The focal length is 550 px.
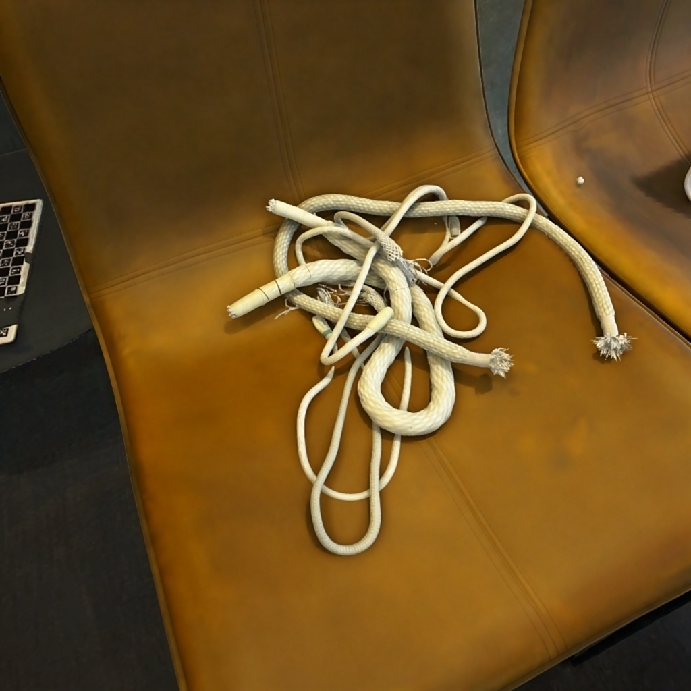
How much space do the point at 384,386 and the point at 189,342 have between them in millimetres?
176

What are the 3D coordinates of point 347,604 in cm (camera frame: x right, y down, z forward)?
(0.1, 17.4, 36.7)

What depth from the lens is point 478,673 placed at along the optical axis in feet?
1.14

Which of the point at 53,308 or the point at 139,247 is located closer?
the point at 139,247

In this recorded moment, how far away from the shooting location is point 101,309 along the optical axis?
46.7 cm

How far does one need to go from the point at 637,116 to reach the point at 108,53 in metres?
0.54

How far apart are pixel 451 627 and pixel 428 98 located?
17.13 inches

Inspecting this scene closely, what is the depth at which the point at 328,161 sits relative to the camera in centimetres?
51.4

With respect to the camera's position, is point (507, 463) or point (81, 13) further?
point (507, 463)

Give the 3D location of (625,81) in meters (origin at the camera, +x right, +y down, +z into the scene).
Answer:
(0.304, -0.286, 0.592)

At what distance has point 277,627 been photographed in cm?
35.1

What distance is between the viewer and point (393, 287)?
0.49m

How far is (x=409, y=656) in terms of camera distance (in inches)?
13.76

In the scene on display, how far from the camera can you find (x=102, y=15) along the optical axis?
359mm

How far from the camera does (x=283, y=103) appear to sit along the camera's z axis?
457mm

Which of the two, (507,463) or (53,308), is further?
(53,308)

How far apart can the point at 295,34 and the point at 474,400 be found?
32.2 cm

